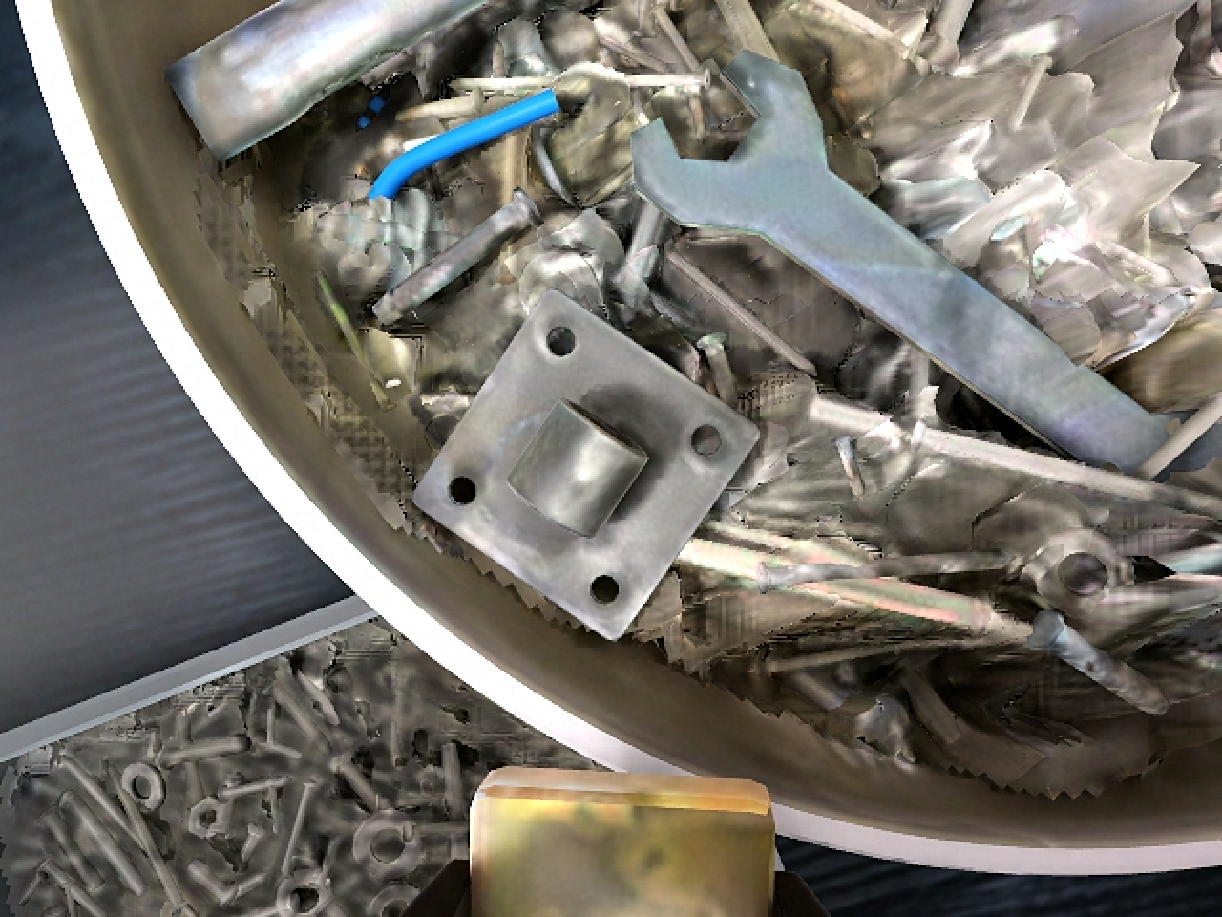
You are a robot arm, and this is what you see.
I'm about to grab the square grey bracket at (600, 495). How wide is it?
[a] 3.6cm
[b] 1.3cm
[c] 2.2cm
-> [a]
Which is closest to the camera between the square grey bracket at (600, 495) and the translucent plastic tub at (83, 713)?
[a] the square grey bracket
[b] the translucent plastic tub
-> [a]
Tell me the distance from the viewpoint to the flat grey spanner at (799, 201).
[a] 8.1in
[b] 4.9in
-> [b]
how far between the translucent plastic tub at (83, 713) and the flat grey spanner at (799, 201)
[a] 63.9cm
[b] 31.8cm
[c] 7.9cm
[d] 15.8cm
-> [d]
